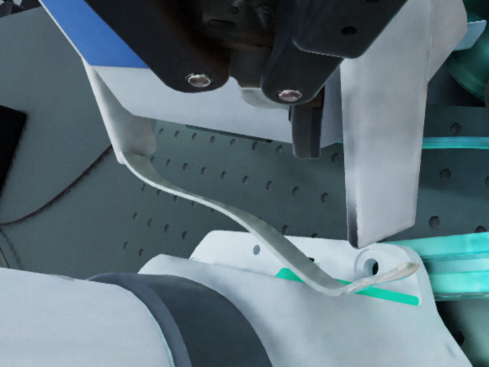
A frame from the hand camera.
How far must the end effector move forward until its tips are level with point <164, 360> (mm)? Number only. 14
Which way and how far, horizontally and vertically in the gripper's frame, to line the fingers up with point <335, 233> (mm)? 6 to the left; 23 up
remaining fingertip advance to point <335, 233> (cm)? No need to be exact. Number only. 19
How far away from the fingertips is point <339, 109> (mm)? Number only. 27
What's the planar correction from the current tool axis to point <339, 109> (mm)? 15 to the left; 16 up
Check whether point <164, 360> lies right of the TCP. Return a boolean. False
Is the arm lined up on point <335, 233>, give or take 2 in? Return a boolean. True
